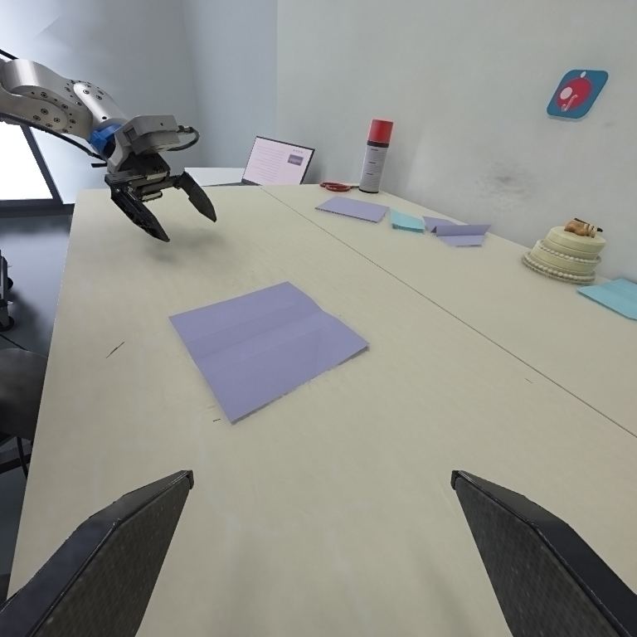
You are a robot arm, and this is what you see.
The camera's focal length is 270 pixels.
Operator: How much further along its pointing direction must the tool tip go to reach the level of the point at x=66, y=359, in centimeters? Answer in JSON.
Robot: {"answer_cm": 14.1}
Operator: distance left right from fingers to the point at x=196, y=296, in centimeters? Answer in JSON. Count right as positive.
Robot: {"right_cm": -14.2}
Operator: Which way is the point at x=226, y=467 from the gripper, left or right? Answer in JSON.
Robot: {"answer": "left"}
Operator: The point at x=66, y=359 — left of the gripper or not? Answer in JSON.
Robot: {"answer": true}
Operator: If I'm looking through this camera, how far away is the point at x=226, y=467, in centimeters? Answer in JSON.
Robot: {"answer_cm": 17.3}
